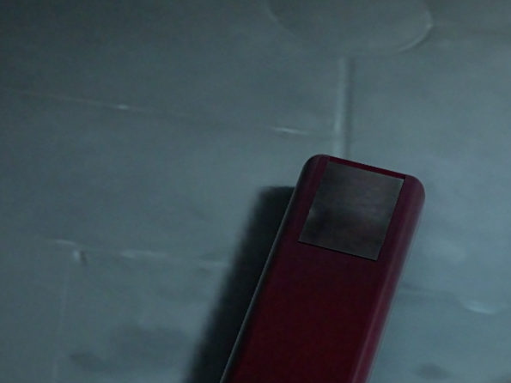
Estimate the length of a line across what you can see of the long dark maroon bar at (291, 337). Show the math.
Real size ≈ 4.7 cm
Opposite edges: (243, 322), (374, 364)
Apparent size = √((374 − 243)² + (364 − 322)²) = 138 px
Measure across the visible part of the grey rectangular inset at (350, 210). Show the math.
Real size ≈ 2.9 cm
Opposite edges: (314, 198), (389, 223)
Apparent size = √((389 − 314)² + (223 − 198)²) = 79 px
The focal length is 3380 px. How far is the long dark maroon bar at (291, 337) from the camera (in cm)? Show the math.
Depth = focal length × real size ÷ apparent size = 3380 × 4.7 ÷ 138 = 115.1 cm
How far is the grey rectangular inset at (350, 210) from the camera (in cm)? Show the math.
Depth = focal length × real size ÷ apparent size = 3380 × 2.9 ÷ 79 = 124.1 cm
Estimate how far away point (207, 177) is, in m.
1.251
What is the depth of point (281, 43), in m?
1.336
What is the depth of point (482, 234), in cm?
125.3
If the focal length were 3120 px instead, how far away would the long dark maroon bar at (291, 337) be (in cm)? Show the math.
Depth = focal length × real size ÷ apparent size = 3120 × 4.7 ÷ 138 = 106.3 cm
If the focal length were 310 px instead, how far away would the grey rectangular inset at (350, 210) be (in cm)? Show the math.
Depth = focal length × real size ÷ apparent size = 310 × 2.9 ÷ 79 = 11.4 cm
